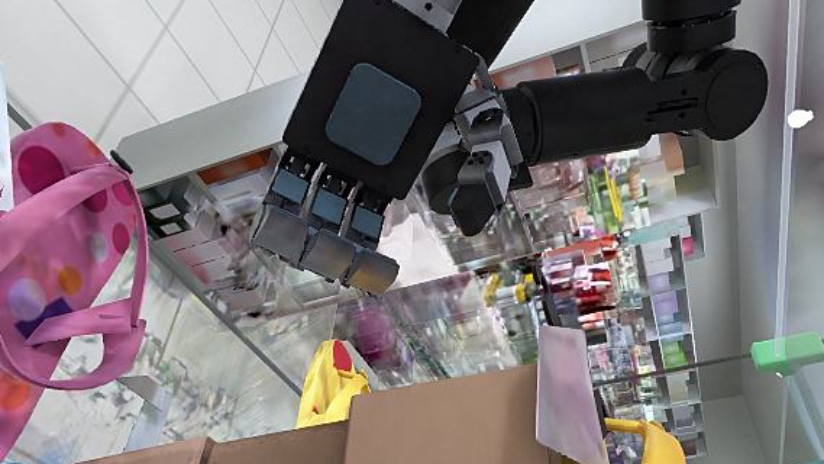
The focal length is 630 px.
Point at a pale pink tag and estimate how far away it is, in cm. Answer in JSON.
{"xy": [568, 373], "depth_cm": 18.8}
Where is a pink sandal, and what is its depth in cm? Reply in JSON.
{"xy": [49, 274], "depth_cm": 23.8}
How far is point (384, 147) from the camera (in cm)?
46.5
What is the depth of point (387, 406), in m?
0.203
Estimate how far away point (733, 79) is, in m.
0.662
